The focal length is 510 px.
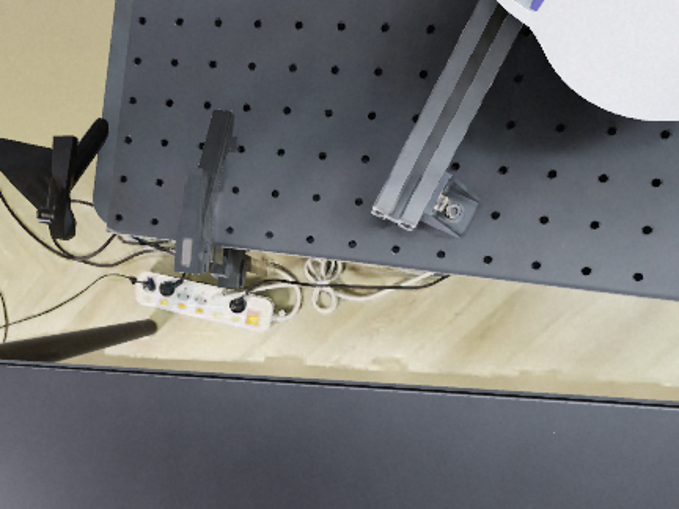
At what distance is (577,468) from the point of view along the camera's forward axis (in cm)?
36.3

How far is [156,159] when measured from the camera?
381 millimetres

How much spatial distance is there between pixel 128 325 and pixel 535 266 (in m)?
0.786

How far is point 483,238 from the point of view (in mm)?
375

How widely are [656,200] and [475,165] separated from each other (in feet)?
0.361

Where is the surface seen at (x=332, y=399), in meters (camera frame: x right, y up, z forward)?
(-0.010, -0.109, 0.368)

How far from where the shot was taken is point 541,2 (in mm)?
318

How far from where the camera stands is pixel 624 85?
0.314m

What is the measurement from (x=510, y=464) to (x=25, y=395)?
373mm

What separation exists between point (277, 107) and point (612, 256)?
24.4 cm

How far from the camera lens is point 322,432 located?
1.202 feet

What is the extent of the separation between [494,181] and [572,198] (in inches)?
1.94

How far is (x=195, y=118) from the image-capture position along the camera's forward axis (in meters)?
0.383

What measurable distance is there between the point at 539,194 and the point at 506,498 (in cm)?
20.6

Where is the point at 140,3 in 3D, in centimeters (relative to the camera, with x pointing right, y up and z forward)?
(-15.7, 18.7, 39.0)

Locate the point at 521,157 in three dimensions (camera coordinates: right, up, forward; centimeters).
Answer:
(11.1, 5.8, 37.9)

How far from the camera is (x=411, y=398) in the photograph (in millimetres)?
368

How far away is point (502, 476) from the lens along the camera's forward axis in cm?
36.3
